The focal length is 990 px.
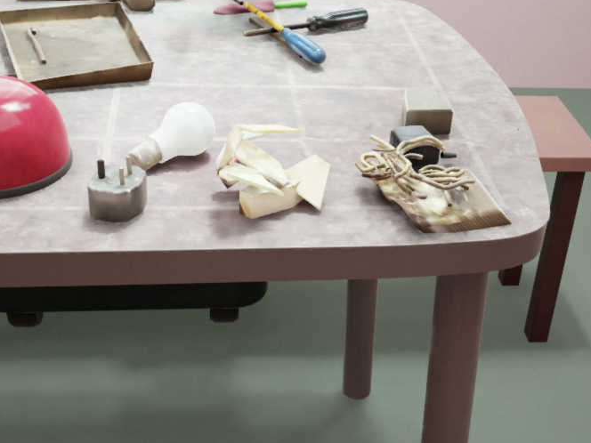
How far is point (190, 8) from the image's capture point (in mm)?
1475

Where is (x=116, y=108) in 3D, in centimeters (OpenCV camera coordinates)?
(-20.8, -13.1, 115.4)

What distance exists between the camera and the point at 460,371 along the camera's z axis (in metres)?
1.080

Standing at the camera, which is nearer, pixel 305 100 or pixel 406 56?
pixel 305 100

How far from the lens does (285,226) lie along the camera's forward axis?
3.096ft

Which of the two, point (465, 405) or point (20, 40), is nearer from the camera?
point (465, 405)

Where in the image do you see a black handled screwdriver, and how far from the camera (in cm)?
[312,25], 139.8 cm

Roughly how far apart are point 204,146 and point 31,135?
17.8 centimetres

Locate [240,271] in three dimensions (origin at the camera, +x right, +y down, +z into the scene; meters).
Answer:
(-0.051, 0.047, 0.920)

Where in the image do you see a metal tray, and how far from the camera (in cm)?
(78, 52), 128.7 cm

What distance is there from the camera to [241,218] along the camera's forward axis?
0.953 metres

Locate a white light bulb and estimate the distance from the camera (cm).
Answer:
(174, 137), 102.4 cm

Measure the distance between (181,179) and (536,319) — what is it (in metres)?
1.219

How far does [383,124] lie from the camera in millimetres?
1154

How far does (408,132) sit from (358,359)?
0.840 metres

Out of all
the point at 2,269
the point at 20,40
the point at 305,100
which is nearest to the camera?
the point at 2,269

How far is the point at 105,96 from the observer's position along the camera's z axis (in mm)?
1183

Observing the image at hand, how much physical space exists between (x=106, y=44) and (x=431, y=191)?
1.790 ft

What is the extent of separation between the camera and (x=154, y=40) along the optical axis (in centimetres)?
135.2

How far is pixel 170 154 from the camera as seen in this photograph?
3.368ft
